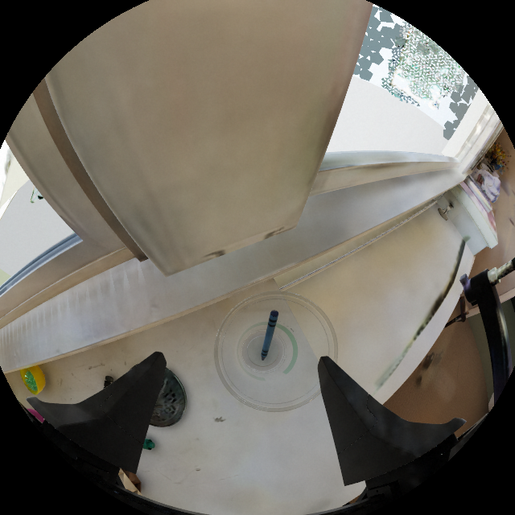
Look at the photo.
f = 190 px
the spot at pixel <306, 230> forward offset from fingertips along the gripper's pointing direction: 159 millimetres
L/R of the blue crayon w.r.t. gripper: right
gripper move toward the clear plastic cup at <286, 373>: 40 millimetres right; 88 millimetres down; 58 millimetres forward
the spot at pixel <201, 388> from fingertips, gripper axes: 60 millimetres left; 134 millimetres down; 63 millimetres forward
